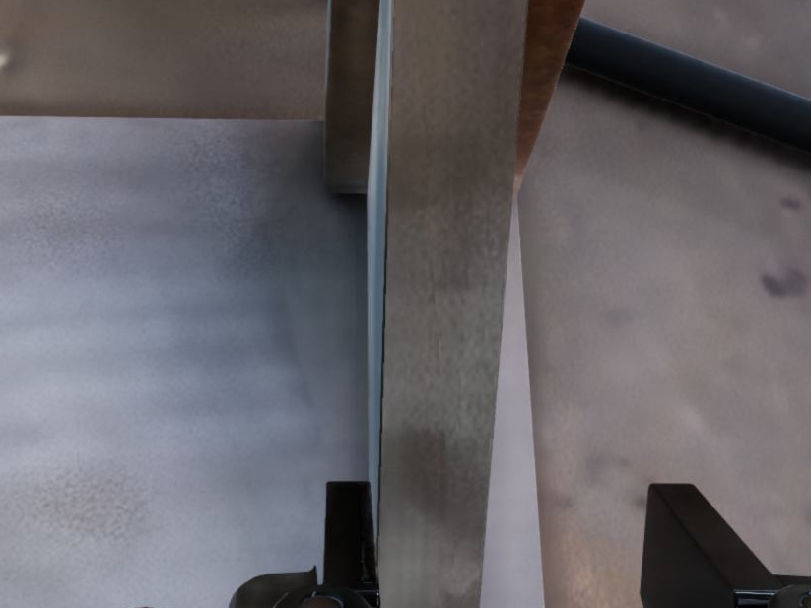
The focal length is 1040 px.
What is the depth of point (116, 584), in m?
0.252
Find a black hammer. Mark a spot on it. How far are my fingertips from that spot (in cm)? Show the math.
Where the fingertips would meet: pixel (505, 534), depth ≈ 16.8 cm
Black hammer: pixel (598, 43), depth ≈ 30.4 cm
Forward = object depth − fingertip depth = 30.4 − 16.8 = 13.6 cm
Right of the fingertips ≈ 4.9 cm
Down from the fingertips ≈ -11.6 cm
Distance = √(forward² + right² + down²) = √(13.6² + 4.9² + (-11.6)²) = 18.5 cm
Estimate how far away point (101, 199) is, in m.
0.289
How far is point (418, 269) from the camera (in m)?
0.184
